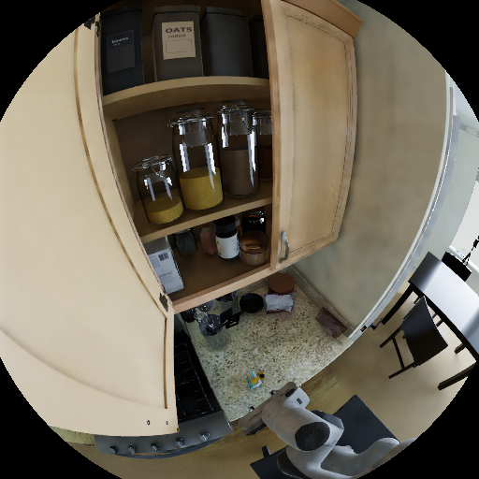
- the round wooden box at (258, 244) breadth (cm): 9.8
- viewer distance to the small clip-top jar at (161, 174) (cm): 34.3
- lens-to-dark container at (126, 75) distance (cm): 21.1
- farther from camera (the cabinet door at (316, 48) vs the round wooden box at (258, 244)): round wooden box
